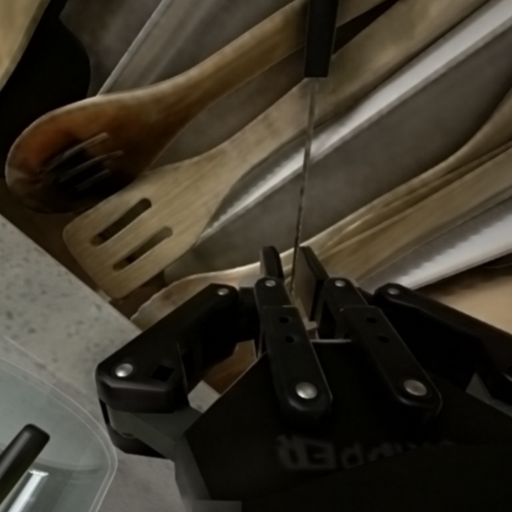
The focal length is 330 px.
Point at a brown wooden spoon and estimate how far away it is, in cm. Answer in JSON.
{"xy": [190, 93], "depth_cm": 16.3}
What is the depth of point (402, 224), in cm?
18.1
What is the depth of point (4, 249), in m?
0.13
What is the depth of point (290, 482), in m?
0.06
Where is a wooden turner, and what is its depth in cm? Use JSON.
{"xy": [354, 258], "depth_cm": 19.5}
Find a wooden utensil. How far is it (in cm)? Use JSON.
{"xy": [351, 73], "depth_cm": 15.7}
